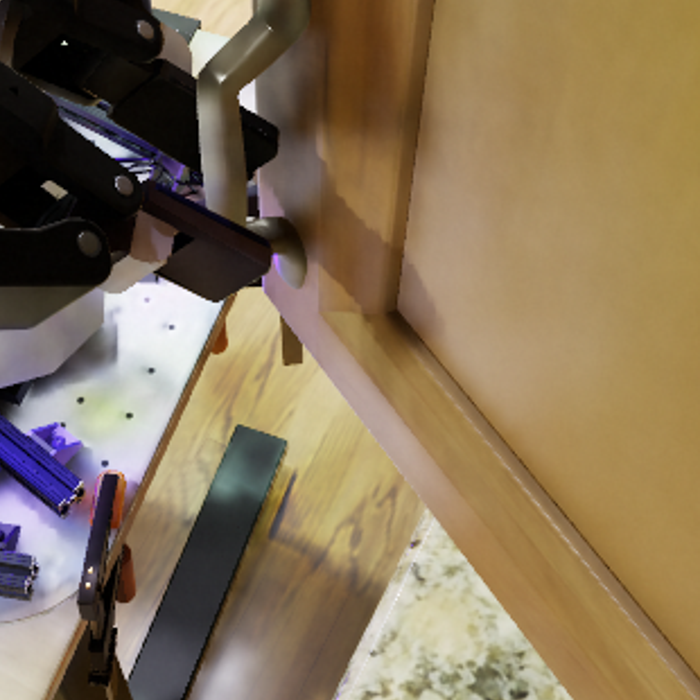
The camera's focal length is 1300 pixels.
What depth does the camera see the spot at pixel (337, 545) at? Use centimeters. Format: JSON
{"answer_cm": 183.7}
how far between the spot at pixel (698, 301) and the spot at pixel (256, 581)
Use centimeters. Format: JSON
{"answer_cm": 163.2}
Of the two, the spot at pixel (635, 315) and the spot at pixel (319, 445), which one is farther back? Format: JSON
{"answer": "spot at pixel (319, 445)"}
